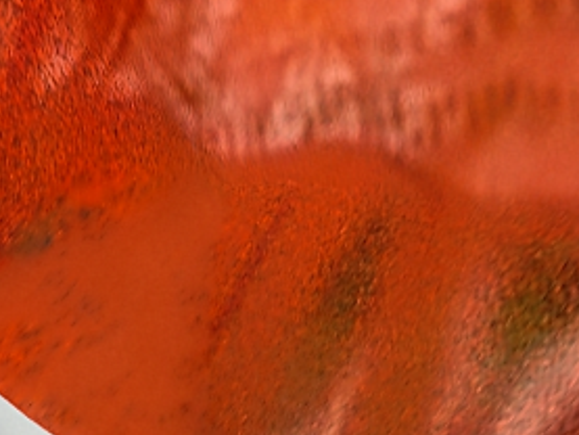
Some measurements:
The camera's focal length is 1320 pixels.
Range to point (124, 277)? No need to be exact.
30cm.

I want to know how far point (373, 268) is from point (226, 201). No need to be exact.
5cm.

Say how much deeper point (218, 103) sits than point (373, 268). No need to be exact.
4cm.

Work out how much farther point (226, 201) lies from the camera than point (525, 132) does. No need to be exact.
4cm.

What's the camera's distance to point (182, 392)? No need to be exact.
27cm.

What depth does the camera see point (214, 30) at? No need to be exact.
31cm.

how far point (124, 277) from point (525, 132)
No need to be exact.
9cm.

